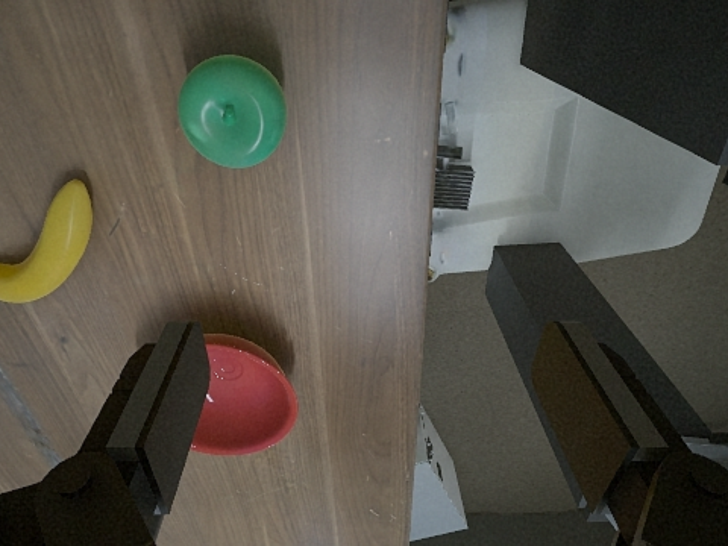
[request] Looking at this photo, what's the depth of the yellow banana at column 5, row 285, in m? Leave out the unit.
[reply] 0.379
[request] Pick the nearer of the surface at column 138, row 487 and the green apple at column 249, row 119.
[reply] surface at column 138, row 487
[request] between the surface at column 322, row 96 and the surface at column 543, row 296 which is further from camera
[reply] surface at column 543, row 296
[request] what is distance of the surface at column 70, row 298 to the camera
Answer in m. Leave out the unit.
[reply] 0.429
[request] Work out how far the surface at column 37, row 458 is from the camera's viewpoint. Answer in m. Leave out the unit.
[reply] 0.565
[request] depth from camera for the surface at column 53, row 278
Answer in m. Leave out the unit.
[reply] 0.378
[request] Distance of the surface at column 37, row 530 from the lens, in m? Leave out the unit.
[reply] 0.069
